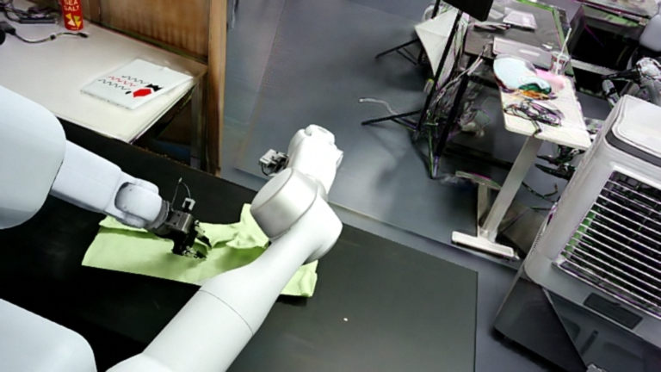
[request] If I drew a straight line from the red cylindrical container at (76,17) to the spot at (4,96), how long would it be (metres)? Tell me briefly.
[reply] About 1.97 m.
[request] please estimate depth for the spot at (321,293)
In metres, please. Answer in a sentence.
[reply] Its depth is about 1.38 m.
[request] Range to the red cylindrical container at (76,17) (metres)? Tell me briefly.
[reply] 2.14 m from the camera.
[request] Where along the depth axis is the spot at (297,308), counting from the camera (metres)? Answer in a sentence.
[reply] That's 1.33 m.
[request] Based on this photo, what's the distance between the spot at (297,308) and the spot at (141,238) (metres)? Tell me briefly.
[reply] Looks like 0.44 m.
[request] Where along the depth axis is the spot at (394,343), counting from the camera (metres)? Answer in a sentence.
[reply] It's about 1.30 m away.
